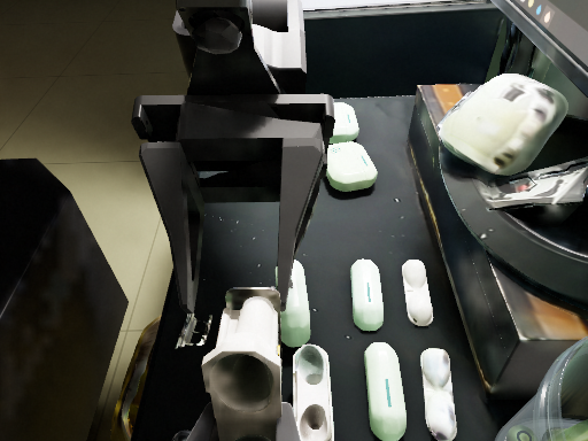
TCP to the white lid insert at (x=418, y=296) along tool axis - 15.2 centimetres.
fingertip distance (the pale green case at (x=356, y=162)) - 30.5 centimetres.
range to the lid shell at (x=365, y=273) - 31.0 centimetres.
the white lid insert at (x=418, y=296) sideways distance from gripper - 9.9 centimetres to the right.
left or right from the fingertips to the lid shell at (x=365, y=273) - Right.
